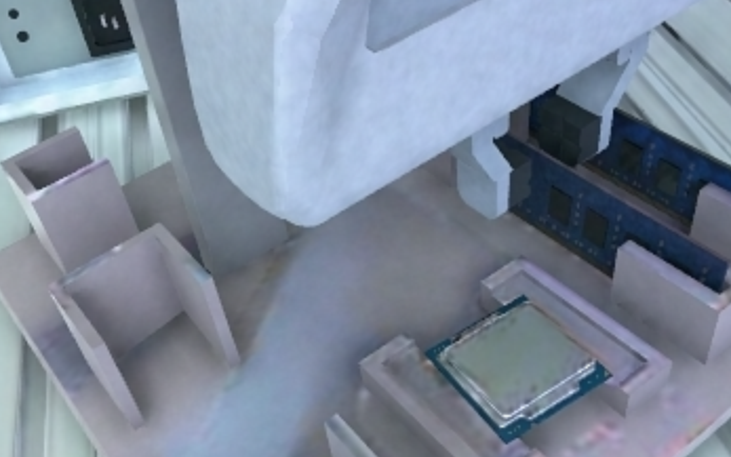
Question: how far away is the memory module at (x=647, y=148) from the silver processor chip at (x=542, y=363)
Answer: About 9.0cm, straight-line.

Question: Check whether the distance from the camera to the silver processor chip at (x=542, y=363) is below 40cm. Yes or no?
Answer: yes

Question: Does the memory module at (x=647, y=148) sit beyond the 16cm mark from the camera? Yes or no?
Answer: yes

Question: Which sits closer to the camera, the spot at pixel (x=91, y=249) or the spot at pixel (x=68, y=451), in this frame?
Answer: The spot at pixel (x=68, y=451) is closer.

